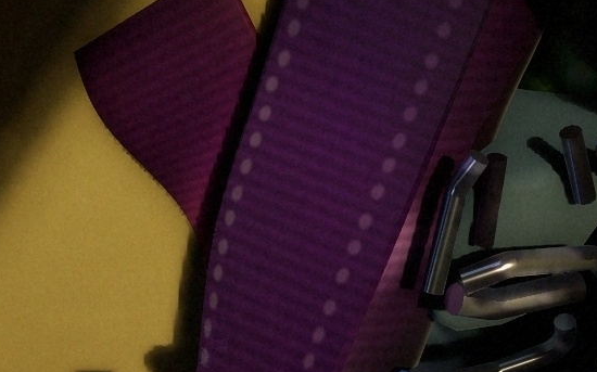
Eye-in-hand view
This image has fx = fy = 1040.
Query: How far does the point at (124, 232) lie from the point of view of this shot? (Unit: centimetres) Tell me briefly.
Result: From the lens, the point at (124, 232) is about 16.9 centimetres away.
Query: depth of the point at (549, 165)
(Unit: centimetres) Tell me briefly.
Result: Seen from the camera, the point at (549, 165) lies at a depth of 12.7 centimetres.
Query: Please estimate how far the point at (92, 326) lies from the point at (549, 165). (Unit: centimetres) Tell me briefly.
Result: From the point at (92, 326) to the point at (549, 165) it is 8.9 centimetres.
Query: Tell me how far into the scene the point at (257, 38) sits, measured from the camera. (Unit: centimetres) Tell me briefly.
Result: The point at (257, 38) is at a depth of 14.4 centimetres.
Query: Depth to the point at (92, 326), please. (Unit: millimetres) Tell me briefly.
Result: The camera sees the point at (92, 326) at a depth of 180 millimetres.
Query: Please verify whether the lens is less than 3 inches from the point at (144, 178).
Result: Nope
